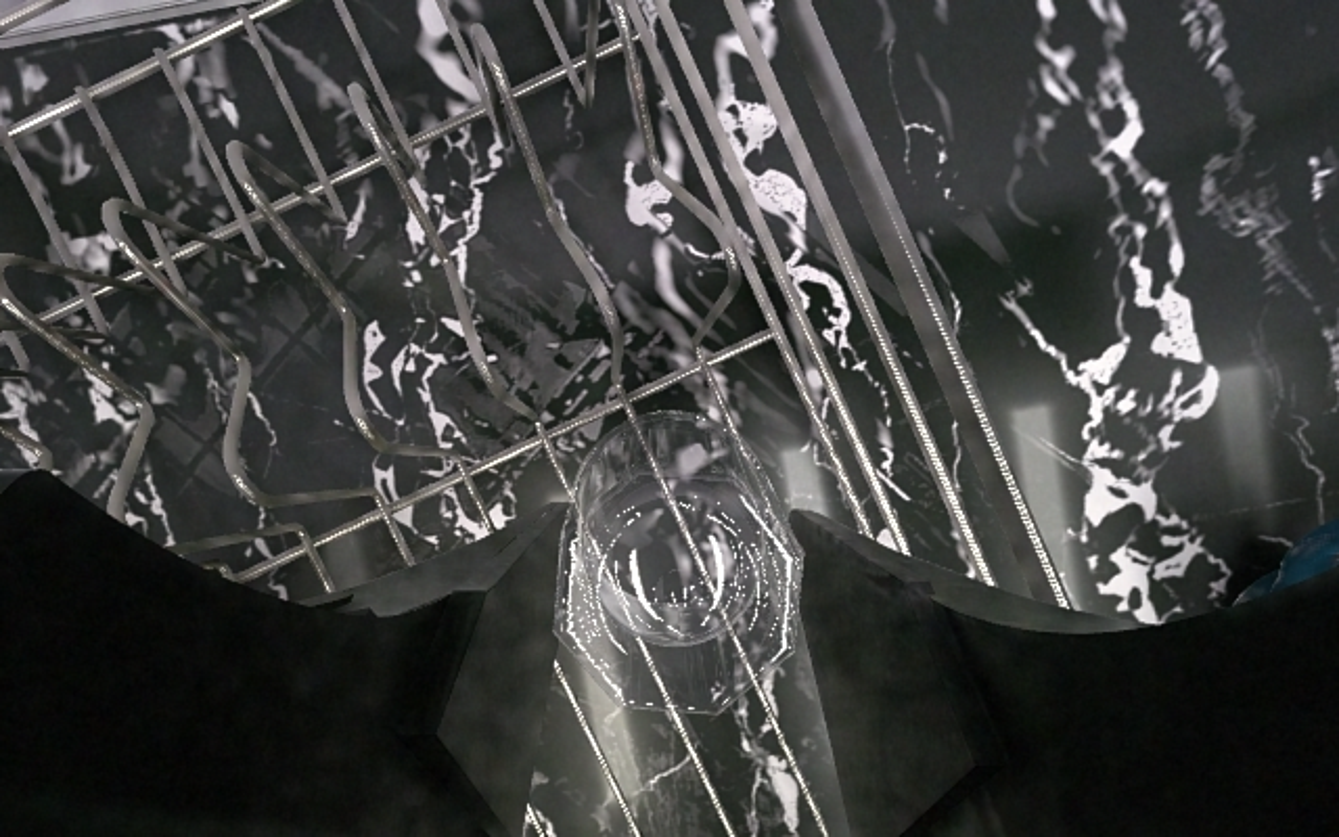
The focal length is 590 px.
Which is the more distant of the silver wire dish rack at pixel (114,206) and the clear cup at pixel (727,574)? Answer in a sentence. The farther one is the silver wire dish rack.
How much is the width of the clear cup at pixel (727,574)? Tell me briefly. About 0.044 m.
